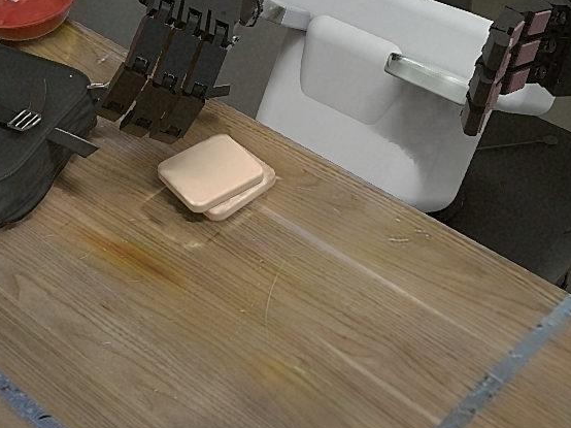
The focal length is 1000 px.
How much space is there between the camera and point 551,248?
1.931 metres

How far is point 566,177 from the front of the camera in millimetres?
1857

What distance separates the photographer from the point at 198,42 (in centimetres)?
106.3

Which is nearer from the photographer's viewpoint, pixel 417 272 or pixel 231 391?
pixel 231 391

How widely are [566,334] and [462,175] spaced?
61.2 centimetres

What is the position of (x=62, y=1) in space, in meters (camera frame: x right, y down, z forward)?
(-0.334, -0.318, 1.481)

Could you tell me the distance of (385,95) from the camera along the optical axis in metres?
1.460

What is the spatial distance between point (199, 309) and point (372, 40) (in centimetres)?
58.3

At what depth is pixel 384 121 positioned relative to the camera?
1473 mm

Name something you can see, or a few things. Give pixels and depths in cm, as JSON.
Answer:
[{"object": "red bowl", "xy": [9, 11], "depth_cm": 148.6}]

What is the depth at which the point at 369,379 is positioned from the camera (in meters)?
0.973

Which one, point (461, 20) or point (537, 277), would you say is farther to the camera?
point (461, 20)

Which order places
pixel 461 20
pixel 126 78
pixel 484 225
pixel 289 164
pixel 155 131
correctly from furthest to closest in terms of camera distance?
1. pixel 484 225
2. pixel 461 20
3. pixel 289 164
4. pixel 155 131
5. pixel 126 78

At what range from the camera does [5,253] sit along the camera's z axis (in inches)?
44.14

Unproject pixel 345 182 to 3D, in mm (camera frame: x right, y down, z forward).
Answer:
(71, -38, 1182)

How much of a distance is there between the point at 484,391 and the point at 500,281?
0.146 meters

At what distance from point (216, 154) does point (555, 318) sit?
0.431 meters

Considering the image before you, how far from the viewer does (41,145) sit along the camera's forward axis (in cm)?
115.7
